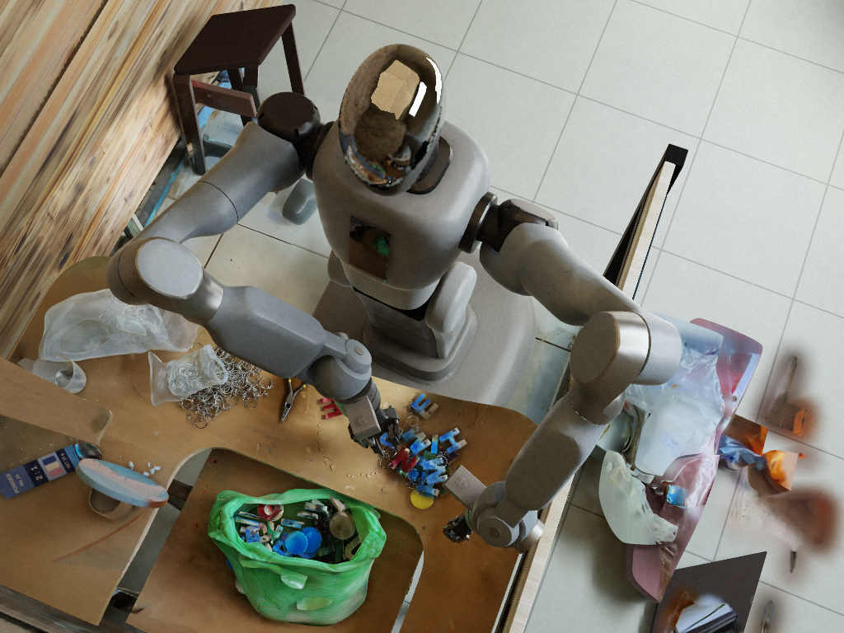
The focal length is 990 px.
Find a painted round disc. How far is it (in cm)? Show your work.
Pixel: (124, 477)
Endpoints: (77, 466), (166, 501)
Size in pixels = √((166 − 77)² + (501 − 466)²) = 96 px
True size ≈ 17.0 cm
Distance from the camera = focal length × true size / size in pixels = 990 × 17.0 / 96 = 175.3 cm
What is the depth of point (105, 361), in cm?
198.4
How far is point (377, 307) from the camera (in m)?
2.063
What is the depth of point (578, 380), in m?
1.281
